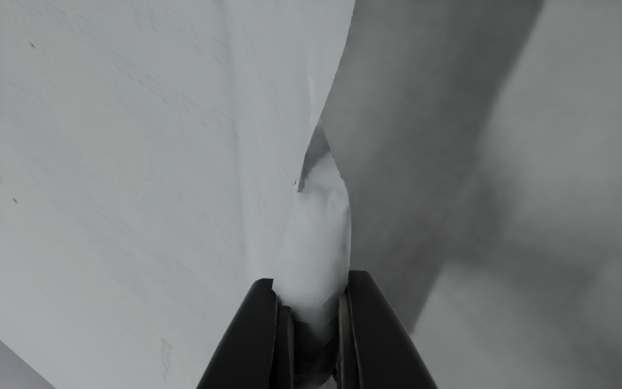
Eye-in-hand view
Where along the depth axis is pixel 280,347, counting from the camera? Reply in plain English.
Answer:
I'd say 8.1 cm.
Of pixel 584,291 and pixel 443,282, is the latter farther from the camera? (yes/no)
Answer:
Yes
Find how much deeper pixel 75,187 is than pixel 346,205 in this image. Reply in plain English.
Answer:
15.9 cm more distance.
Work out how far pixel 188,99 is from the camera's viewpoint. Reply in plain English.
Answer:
Pixel 188,99 sits about 16.1 cm away.
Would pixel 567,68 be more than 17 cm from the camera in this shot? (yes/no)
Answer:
No
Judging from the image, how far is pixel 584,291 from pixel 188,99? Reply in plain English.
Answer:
About 9.0 cm, straight-line.
